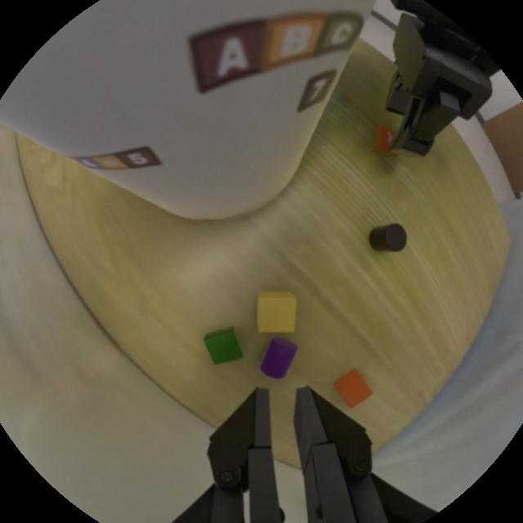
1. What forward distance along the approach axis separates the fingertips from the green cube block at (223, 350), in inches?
Around 3.8 in
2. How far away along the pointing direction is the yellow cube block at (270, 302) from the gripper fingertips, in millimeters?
Around 84 mm
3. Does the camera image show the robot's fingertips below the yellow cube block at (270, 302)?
Yes
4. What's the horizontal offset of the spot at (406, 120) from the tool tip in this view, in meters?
Right: 0.111 m
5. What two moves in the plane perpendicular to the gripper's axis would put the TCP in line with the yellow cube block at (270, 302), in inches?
Left: 0.1 in, up: 1.4 in
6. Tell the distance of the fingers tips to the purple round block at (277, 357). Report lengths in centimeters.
Around 8.7 cm
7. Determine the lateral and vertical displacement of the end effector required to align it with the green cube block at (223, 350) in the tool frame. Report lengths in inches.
Left: 1.8 in, down: 0.6 in
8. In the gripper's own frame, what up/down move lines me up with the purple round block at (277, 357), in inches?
Down: 0.6 in
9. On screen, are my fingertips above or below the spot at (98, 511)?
Above
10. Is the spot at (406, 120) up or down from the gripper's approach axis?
Up
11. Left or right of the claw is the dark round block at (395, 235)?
Right
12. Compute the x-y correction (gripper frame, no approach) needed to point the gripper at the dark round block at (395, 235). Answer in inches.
Right: 4.5 in, up: 3.7 in
